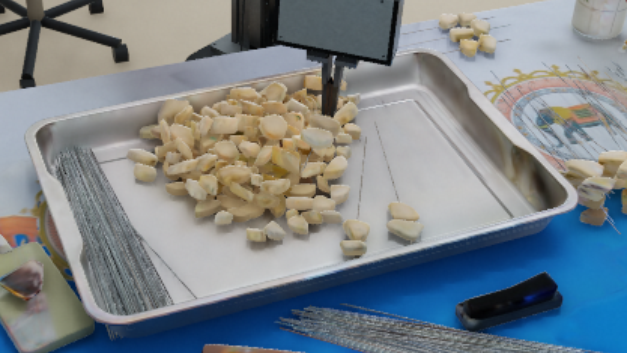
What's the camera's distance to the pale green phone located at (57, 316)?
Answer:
about 1.19 meters
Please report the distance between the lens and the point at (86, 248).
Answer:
about 1.29 meters
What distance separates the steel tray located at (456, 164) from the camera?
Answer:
about 1.45 meters
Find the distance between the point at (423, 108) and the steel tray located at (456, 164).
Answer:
about 0.13 meters
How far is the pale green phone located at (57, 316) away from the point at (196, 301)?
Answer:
about 0.15 meters
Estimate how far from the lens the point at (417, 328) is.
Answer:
about 1.22 meters
